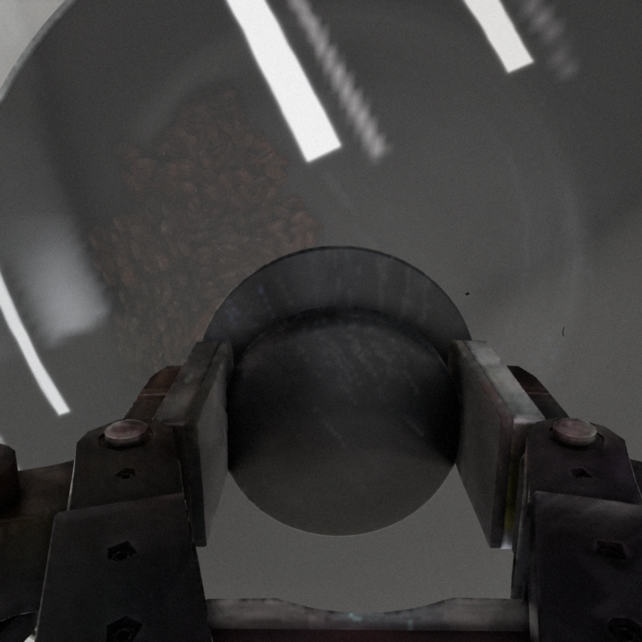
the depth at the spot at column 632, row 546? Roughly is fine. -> around 5 cm
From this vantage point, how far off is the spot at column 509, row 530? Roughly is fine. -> around 10 cm
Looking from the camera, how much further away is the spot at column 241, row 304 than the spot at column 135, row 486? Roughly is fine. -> around 6 cm
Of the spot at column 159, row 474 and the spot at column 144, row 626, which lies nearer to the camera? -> the spot at column 144, row 626
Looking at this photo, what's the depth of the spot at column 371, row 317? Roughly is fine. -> around 11 cm
